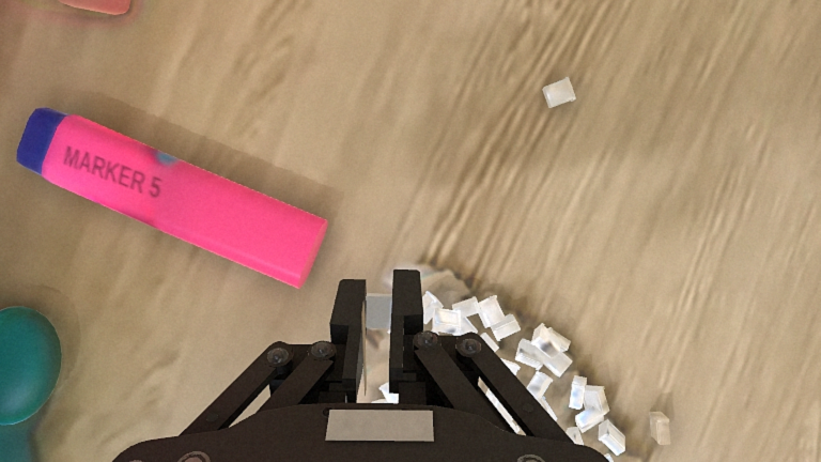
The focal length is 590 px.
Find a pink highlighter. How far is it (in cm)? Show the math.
Pixel: (260, 227)
Endpoints: (23, 132), (316, 256)
Apparent size = sqrt((316 - 23)^2 + (256 - 132)^2) = 318 px
Real size: about 11.2 cm
Depth = focal length * real size / apparent size = 590 * 11.2 / 318 = 20.8 cm
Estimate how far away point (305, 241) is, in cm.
20.3
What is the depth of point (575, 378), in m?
0.210
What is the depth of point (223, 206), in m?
0.204
